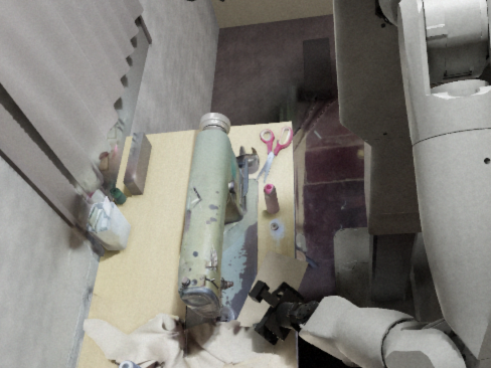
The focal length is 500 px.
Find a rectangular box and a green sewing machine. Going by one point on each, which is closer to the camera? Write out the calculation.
Rectangular box: at (135, 180), depth ≈ 144.7 cm
Green sewing machine: at (211, 239), depth ≈ 112.1 cm
Depths: 112.1 < 144.7
Closer to the camera: green sewing machine
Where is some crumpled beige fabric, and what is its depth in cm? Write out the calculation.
Position in the image: (193, 347)
Edges: (101, 349), (250, 363)
Size in pixels = sqrt((250 - 101)^2 + (363 - 349)^2) = 150 px
Physical size ≈ 38.6 cm
Depth = focal length * physical size / size in pixels = 500 * 38.6 / 150 = 128.7 cm
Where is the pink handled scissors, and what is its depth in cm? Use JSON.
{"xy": [270, 152], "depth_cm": 148.9}
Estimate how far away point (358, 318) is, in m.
0.810
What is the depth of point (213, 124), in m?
1.307
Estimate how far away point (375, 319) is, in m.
0.769
